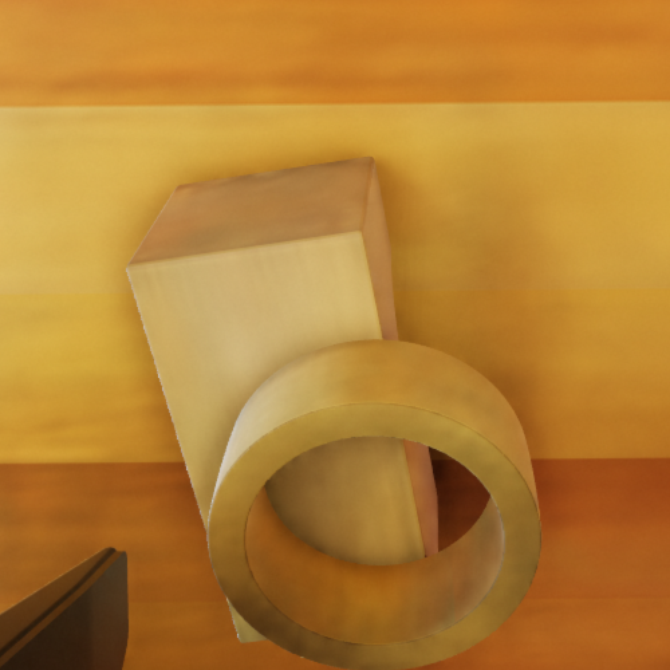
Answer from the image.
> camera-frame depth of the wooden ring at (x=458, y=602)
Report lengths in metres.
approximately 0.134 metres
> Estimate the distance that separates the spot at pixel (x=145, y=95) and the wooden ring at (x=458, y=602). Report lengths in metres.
approximately 0.081 metres
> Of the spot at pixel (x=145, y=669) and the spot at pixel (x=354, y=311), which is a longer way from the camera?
the spot at pixel (x=145, y=669)
